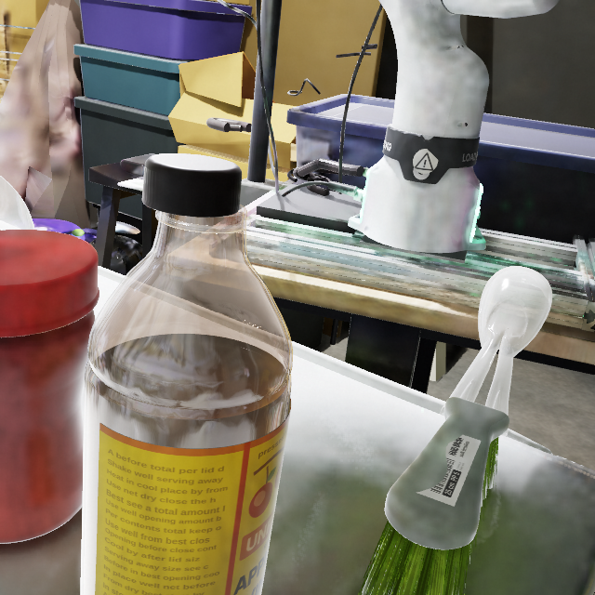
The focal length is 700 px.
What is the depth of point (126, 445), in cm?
20.6
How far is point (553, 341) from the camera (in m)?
0.82
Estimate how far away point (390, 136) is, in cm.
87.6
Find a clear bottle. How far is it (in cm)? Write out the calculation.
Location: (163, 330)
Edges: (83, 398), (290, 401)
Apparent size = sqrt((290 - 83)^2 + (401 - 398)^2) = 207 px
True size ≈ 6.4 cm
Distance from the camera = focal length * true size / apparent size = 700 * 6.4 / 207 = 21.6 cm
